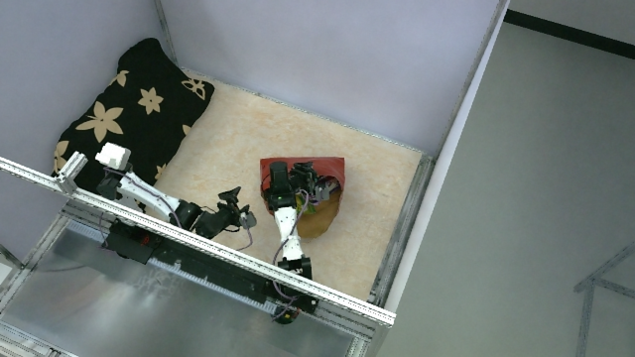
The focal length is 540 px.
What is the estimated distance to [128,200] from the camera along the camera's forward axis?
5.633 ft

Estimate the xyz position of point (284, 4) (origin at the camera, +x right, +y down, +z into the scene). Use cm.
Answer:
(-11.8, -61.6, 190.5)

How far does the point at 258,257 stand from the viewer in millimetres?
1943

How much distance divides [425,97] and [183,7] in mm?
1013

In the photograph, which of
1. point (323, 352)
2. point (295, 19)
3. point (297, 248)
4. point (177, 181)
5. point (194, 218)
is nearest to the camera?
point (297, 248)

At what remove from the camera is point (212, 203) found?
6.726 ft

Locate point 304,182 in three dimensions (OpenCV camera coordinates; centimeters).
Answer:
(-4.1, 1.4, 166.7)

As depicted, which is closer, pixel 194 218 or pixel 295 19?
pixel 194 218

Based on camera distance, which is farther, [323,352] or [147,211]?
[147,211]

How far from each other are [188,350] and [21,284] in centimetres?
64.5

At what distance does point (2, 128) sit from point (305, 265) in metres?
0.997

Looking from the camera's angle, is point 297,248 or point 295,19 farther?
point 295,19

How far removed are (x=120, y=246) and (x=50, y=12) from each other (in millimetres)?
815

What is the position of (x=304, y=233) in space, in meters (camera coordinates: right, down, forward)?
(-0.049, 0.200, 1.952)

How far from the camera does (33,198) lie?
1.849 meters

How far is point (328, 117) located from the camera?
7.542 ft

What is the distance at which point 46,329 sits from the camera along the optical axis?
5.854ft

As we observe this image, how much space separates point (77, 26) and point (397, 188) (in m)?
1.271

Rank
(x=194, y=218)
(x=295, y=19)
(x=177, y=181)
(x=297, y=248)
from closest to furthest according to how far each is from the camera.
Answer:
(x=297, y=248) → (x=194, y=218) → (x=295, y=19) → (x=177, y=181)

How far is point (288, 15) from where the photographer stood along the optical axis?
194.0cm

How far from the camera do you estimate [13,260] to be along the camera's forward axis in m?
1.839

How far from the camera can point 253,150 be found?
218.3cm

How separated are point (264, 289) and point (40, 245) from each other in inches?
32.80
